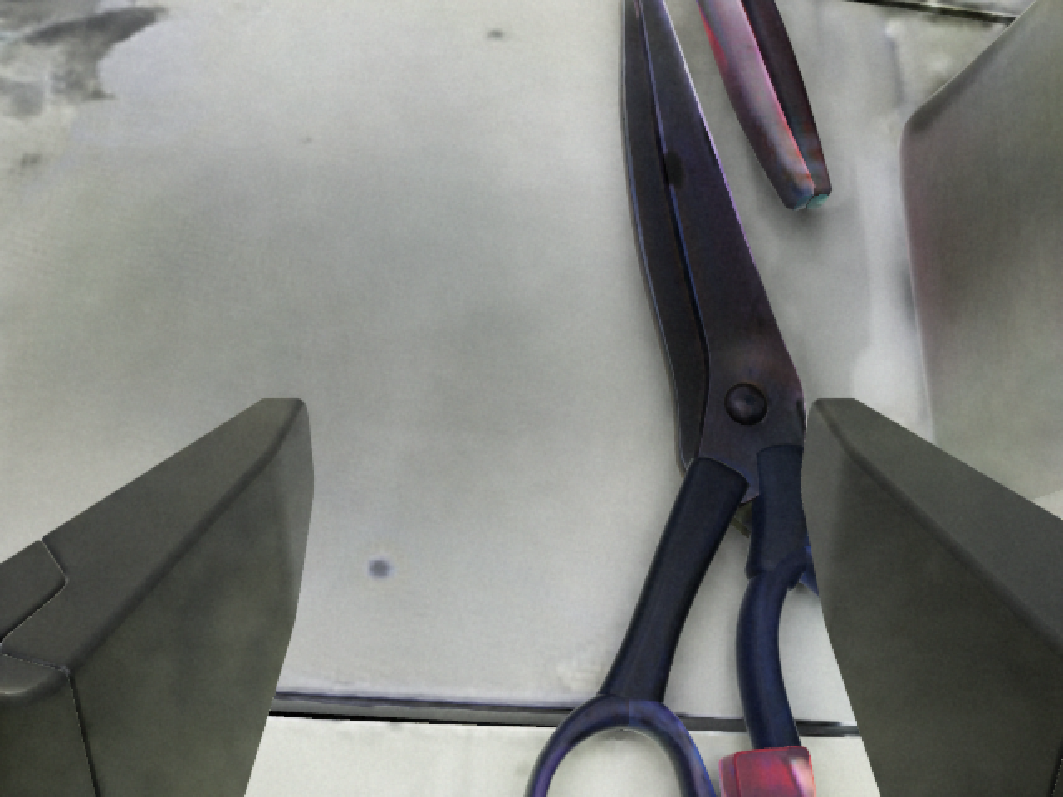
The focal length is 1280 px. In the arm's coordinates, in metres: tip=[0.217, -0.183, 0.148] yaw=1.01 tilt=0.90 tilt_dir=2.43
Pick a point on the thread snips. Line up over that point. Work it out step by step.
Thread snips: pixel (776, 127)
Where the gripper would land: (418, 678)
Offset right in the image ≈ 0.075 m
Offset up in the image ≈ 0.125 m
Image right, in the arm's axes = (cos(yaw), sin(yaw)) = (cos(1.01), sin(1.01)) = (0.532, 0.847)
Image up, in the arm's axes = (-sin(yaw), cos(yaw)) = (-0.847, 0.532)
Move = offset right * image right + offset up * image up = 0.075 * (0.532, 0.847) + 0.125 * (-0.847, 0.532) = (-0.066, 0.130) m
New position = tip + move = (0.217, -0.183) + (-0.066, 0.130) = (0.151, -0.053) m
Length of the move = sqrt((-0.066)^2 + 0.130^2) = 0.146 m
Lined up before the move (within 0.02 m)? 0.146 >= 0.02, so no
